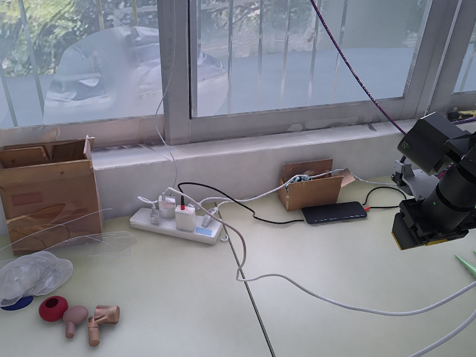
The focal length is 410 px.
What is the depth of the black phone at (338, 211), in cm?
108.1
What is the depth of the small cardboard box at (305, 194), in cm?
102.5
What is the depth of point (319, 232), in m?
0.963
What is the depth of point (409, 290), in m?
0.816
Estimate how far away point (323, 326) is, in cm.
74.6
